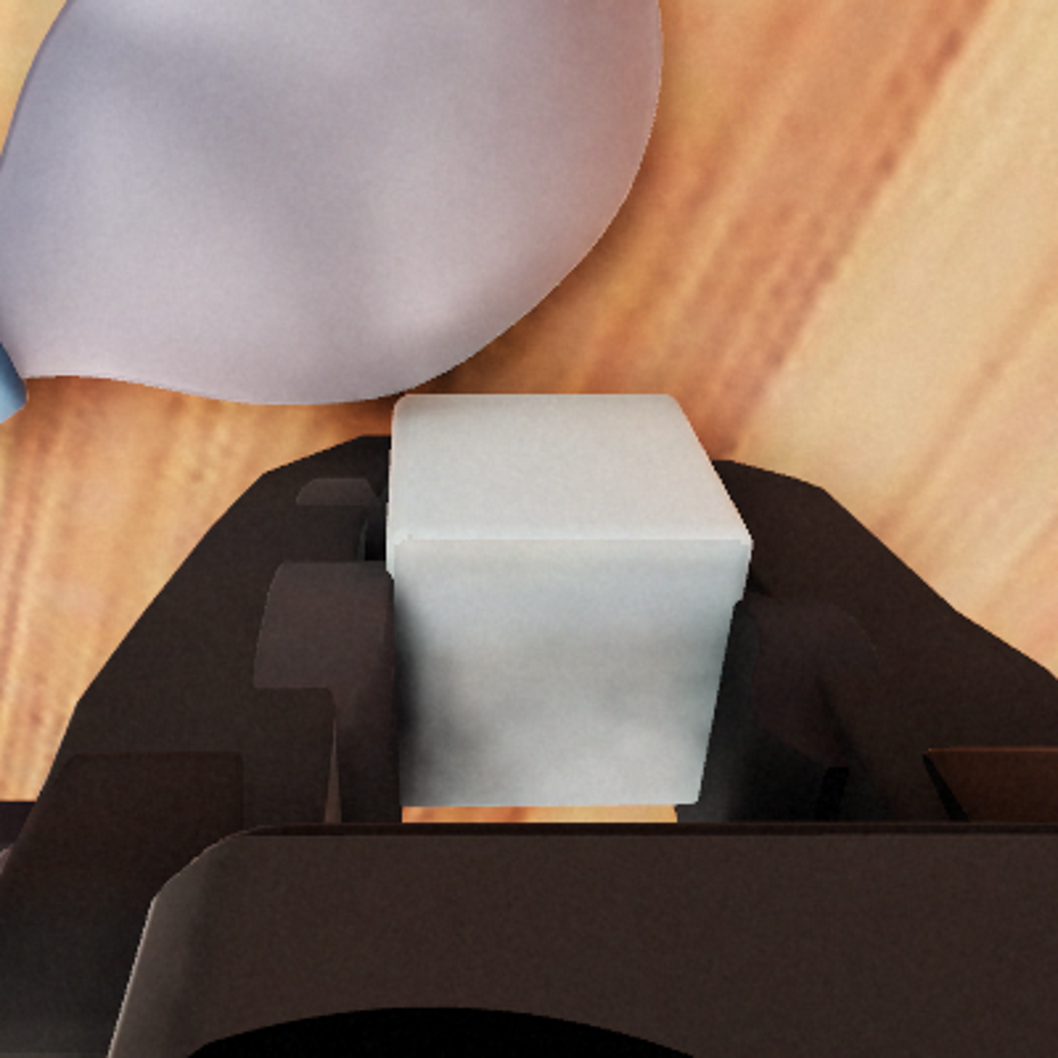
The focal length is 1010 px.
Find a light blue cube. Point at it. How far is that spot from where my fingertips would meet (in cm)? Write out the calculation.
Where the fingertips would meet: at (529, 595), depth: about 9.1 cm
Light blue cube: at (583, 564), depth: about 6.6 cm
Ahead = object depth - fingertip depth = 6.6 - 9.1 = -2.5 cm
Right of the fingertips: about 0.1 cm
Down from the fingertips: about -0.4 cm
Distance = sqrt(ahead^2 + right^2 + down^2) = sqrt((-2.5)^2 + 0.1^2 + (-0.4)^2) = 2.5 cm
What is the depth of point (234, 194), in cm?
6.4
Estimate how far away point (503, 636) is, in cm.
6.9
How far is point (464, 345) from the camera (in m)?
0.071
